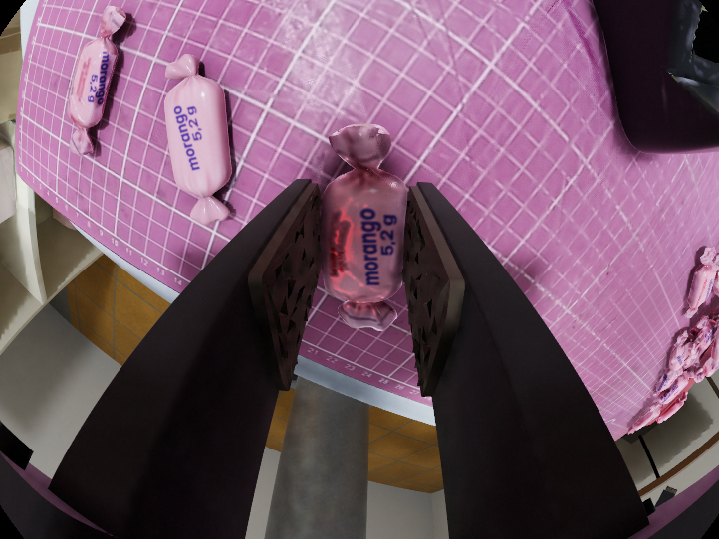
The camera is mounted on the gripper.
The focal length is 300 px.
Q1. What distance separates the spot at pixel <626, 302> from the pink wrapped candy @ <203, 113>? Tell me briefly.
A1. Straight line: 20.5 cm.

Q2. What distance separates the spot at pixel <287, 389> from the spot at pixel <432, 46>? Tell me briefly.
A2. Straight line: 9.6 cm.

Q3. What distance separates the spot at pixel <184, 259> from the spot at pixel <614, 226>? Tell me briefly.
A3. Straight line: 18.5 cm.

Q4. What distance separates the spot at pixel <131, 194> from the spot at pixel <200, 92>? Tell me briefly.
A4. Straight line: 6.0 cm.

Q5. Find the depth of the pink wrapped candy @ <203, 113>. Tell me briefly.
A5. 7.1 cm.

